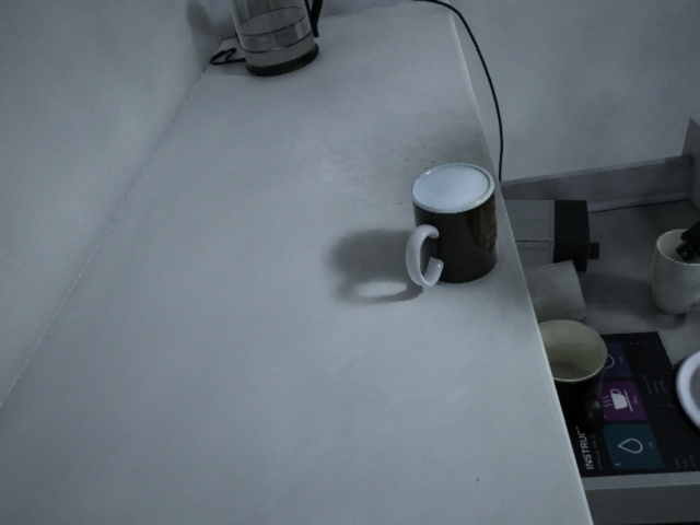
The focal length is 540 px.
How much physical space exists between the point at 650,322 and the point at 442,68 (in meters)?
0.573

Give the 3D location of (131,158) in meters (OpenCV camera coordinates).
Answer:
(-0.370, -0.177, 0.917)

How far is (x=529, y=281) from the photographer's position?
0.807 m

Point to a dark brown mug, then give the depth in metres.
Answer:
(468, 229), 0.540 metres

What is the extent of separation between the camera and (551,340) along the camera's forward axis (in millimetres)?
670

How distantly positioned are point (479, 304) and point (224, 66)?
3.168 ft

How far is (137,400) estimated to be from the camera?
56.0cm

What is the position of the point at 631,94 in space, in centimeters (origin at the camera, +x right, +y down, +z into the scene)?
(76.2, -45.4, 146.6)

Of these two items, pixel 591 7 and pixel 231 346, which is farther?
pixel 591 7

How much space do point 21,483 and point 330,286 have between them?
361 mm

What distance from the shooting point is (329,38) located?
4.132 ft

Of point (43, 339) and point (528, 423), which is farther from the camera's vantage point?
point (43, 339)

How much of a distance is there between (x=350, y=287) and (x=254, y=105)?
0.585m

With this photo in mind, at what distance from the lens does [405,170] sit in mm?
780

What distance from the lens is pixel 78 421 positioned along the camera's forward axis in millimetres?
556

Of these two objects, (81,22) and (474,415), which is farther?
(81,22)

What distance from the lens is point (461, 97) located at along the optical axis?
35.82 inches

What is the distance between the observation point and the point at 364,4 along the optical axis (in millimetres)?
1344
